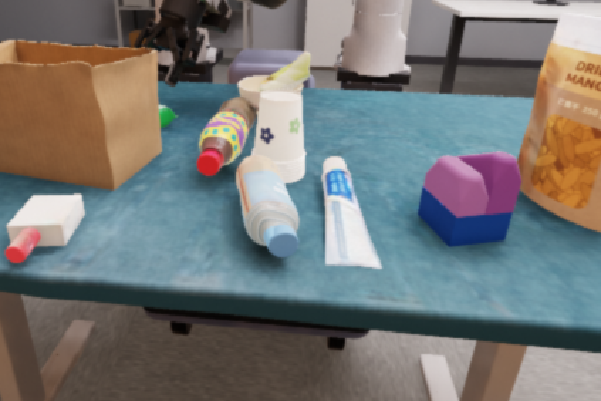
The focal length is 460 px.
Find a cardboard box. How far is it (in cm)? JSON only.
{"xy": [100, 97], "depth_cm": 55.9}
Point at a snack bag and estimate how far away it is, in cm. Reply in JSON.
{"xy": [286, 77], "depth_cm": 82.0}
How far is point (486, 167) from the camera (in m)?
0.487
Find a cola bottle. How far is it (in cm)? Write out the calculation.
Pixel: (226, 132)
Edge pixels: (211, 118), (246, 137)
Size in the image = sqrt((246 - 211)**2 + (137 - 118)**2) = 40 px
Physical size ~ 5.7 cm
Depth = focal length * physical size / size in the image = 460 * 5.7 / 40 = 65.5 cm
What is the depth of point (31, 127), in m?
0.600
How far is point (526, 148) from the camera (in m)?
0.603
